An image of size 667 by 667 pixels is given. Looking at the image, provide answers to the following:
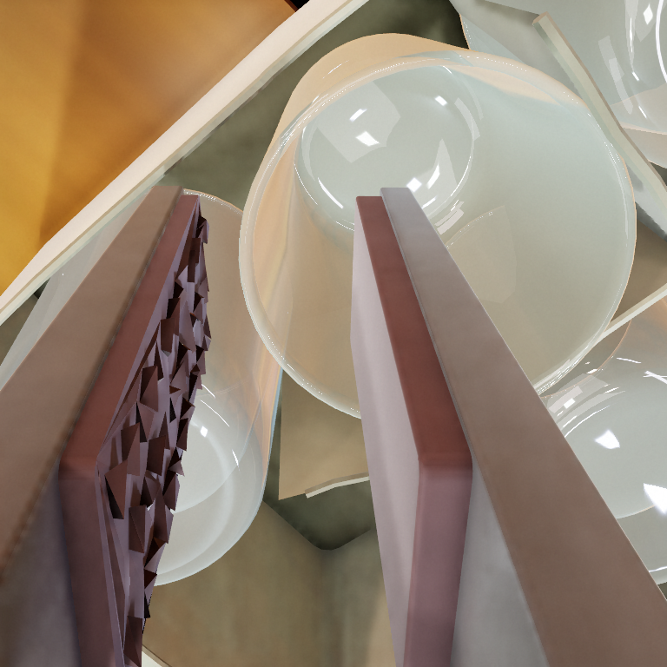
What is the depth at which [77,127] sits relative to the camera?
6.15 inches

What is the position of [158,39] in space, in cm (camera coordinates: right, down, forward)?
(-3.3, -5.6, 15.0)

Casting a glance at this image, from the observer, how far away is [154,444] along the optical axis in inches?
2.36

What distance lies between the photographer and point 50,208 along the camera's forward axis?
16.3 cm

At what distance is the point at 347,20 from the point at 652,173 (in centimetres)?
7.6

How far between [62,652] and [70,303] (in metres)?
0.027

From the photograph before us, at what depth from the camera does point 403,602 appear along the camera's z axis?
51 millimetres

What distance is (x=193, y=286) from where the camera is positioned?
0.084 meters

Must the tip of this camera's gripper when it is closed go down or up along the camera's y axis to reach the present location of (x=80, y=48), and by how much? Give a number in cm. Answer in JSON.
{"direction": "up", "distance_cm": 4.6}

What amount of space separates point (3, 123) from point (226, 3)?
50 millimetres

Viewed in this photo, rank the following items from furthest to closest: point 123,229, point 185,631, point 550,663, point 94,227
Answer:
point 185,631 → point 94,227 → point 123,229 → point 550,663

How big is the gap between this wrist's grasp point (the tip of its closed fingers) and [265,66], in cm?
2.6

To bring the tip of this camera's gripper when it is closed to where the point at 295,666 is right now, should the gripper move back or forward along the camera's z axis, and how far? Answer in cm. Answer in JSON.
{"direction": "forward", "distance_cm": 6.4}

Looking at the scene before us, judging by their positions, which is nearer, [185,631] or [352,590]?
[185,631]

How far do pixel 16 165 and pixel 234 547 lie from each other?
91 mm

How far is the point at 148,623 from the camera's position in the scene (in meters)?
0.134

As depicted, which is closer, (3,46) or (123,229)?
(123,229)

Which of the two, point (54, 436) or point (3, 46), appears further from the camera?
point (3, 46)

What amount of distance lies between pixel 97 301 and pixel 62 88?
107 mm

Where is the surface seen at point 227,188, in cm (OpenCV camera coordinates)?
(-2.1, -2.9, 16.0)

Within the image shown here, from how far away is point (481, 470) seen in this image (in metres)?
0.043

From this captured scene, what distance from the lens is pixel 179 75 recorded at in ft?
0.501

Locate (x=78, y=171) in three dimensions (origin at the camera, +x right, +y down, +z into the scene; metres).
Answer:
(-0.051, -0.033, 0.160)

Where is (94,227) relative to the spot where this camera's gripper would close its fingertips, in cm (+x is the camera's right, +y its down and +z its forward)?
(-2.3, -0.5, 0.1)

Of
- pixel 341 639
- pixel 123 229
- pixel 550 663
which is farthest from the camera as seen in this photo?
pixel 341 639

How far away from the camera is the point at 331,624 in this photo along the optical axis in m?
0.180
